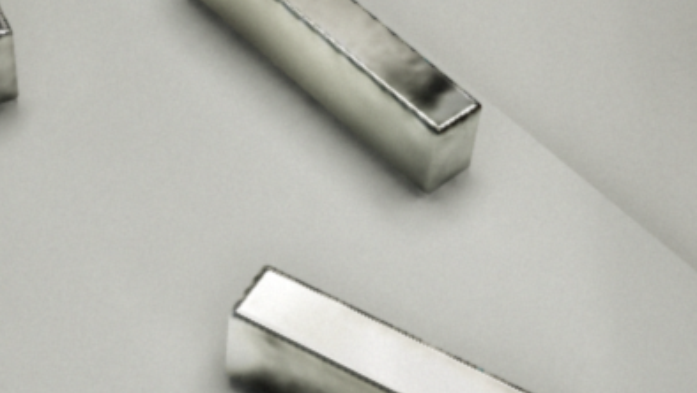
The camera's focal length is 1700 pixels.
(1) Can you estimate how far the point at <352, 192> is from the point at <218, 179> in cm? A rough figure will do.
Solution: That's roughly 2 centimeters.
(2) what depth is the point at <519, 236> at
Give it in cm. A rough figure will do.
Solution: It's 27 centimeters away.
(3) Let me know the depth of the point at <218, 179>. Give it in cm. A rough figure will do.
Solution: The depth is 27 centimeters.
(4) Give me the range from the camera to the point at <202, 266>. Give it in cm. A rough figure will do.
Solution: The point at <202, 266> sits about 26 centimeters away.
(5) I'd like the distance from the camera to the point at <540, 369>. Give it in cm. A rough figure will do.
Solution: I'd say 25 centimeters.
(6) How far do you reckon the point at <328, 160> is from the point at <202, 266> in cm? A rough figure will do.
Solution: Straight line: 3 centimeters.
